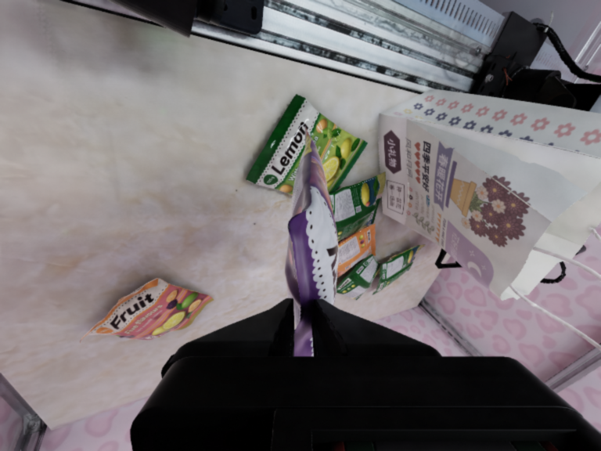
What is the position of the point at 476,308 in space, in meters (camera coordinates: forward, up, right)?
(0.853, -0.300, 0.632)

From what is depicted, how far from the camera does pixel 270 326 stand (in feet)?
0.21

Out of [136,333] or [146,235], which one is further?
[136,333]

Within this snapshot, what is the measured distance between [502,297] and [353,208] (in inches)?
9.81

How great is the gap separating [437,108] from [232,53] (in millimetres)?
319

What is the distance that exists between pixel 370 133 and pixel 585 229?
0.32 m

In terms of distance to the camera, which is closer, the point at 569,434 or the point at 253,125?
the point at 569,434

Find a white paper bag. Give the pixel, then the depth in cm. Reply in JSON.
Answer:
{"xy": [484, 193], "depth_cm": 27.0}

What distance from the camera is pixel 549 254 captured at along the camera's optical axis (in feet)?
0.74

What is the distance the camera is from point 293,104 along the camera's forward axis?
32.1 centimetres

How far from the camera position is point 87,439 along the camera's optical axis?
501 millimetres

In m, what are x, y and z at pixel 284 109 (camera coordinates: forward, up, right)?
(0.328, 0.161, -0.022)

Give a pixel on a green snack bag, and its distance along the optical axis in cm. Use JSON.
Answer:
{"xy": [390, 269], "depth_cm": 62.2}

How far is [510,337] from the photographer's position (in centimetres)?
76.7

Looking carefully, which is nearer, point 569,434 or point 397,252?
point 569,434

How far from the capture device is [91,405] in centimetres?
48.8

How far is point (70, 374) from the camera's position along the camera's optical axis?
1.388 feet

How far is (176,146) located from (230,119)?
0.08m

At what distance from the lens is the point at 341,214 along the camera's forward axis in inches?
16.83
